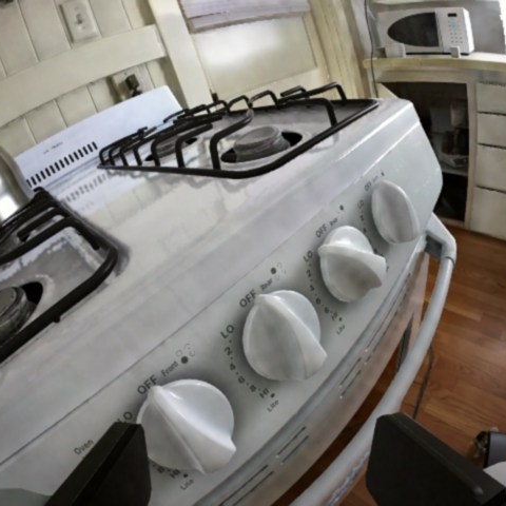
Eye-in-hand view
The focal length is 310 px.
**Question:** Determine if the black stove grate at column 42, row 196 is positioned left of the end effector.
1: Yes
2: No
**Answer:** 1

**Question:** How far left or right of the fingertips is the knob at column 205, row 421? Give it in mm.
**Answer:** Left by 19 mm.

**Question:** Determine the left-right offset of the spot at column 185, row 411 from the fingertips.
1: left by 27 mm
2: right by 27 mm
**Answer:** 1

**Question:** So how far away from us is the knob at column 205, row 421 in this picture?
1: 78 mm
2: 226 mm
3: 385 mm
4: 133 mm
**Answer:** 4

**Question:** Give the horizontal offset in the image from the fingertips to the spot at column 216, row 421. Give it in mm.
**Answer:** Left by 14 mm.

**Question:** In the wrist cam view, is the black stove grate at column 42, row 196 up or down from where the gripper points, and by how much?
1: up by 140 mm
2: down by 140 mm
**Answer:** 1

**Question:** In this image, how far are the gripper's fingertips from the spot at column 255, row 353?
1: 27 mm
2: 92 mm
3: 50 mm
**Answer:** 2

